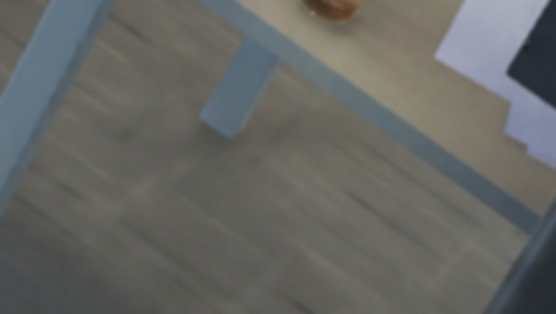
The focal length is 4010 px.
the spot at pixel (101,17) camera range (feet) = 13.4
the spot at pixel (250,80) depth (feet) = 16.6
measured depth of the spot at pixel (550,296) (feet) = 10.8
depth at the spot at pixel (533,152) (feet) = 12.7
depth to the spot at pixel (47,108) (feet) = 13.5
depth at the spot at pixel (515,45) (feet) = 13.2
